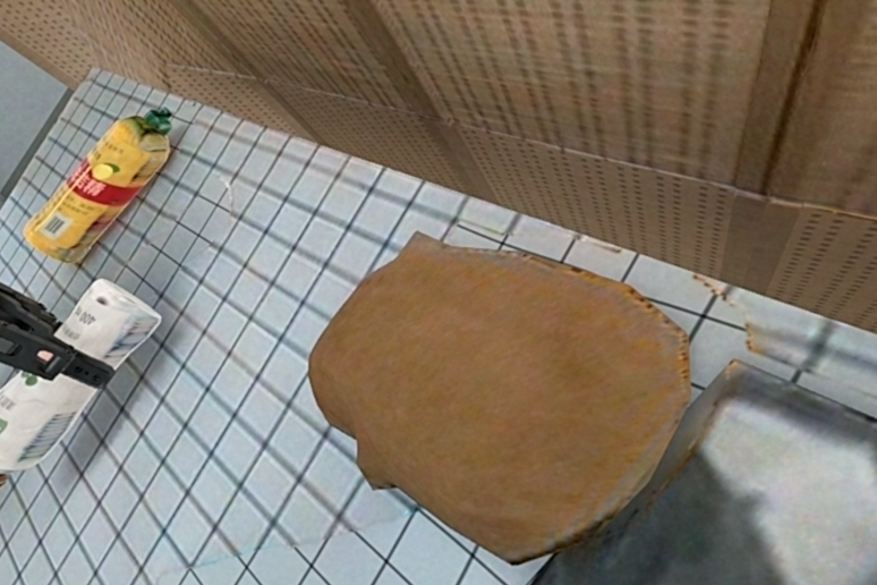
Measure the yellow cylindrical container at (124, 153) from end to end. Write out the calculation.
True size ≈ 20.1 cm
Endpoints: (43, 253), (152, 128)
Size in pixels = √((152 − 43)² + (253 − 128)²) = 166 px
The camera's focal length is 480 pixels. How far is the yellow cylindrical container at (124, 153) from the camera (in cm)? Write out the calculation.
Depth = focal length × true size ÷ size in pixels = 480 × 20.1 ÷ 166 = 58.1 cm
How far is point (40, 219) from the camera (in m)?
0.575
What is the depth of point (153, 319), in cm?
44.5
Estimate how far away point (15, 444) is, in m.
0.402
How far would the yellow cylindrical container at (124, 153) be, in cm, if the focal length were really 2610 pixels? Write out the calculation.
Depth = focal length × true size ÷ size in pixels = 2610 × 20.1 ÷ 166 = 316.0 cm
